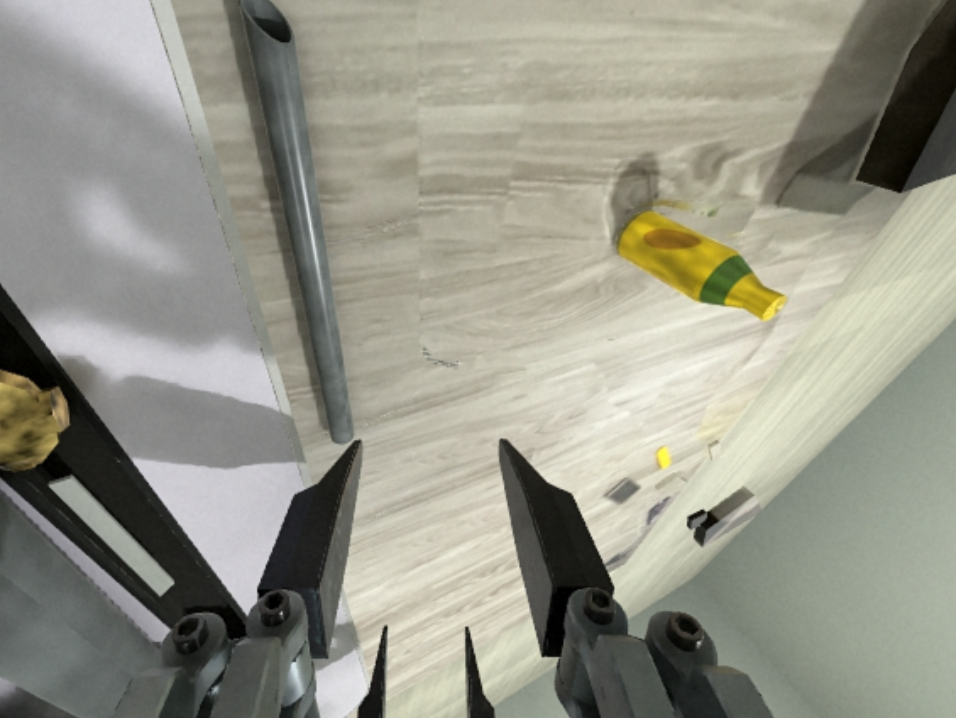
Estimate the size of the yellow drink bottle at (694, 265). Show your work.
True size ~ 14.3 cm
Opposite edges: (621, 228), (747, 292)
Size in pixels = sqrt((747 - 621)**2 + (292 - 228)**2) = 141 px
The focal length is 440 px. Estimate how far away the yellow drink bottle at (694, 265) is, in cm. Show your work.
Distance = focal length * true size / size in pixels = 440 * 14.3 / 141 = 44.6 cm
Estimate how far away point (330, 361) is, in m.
0.397
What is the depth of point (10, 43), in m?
0.057
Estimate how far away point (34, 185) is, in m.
0.066
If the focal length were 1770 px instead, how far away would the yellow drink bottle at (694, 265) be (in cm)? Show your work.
Distance = focal length * true size / size in pixels = 1770 * 14.3 / 141 = 179.5 cm
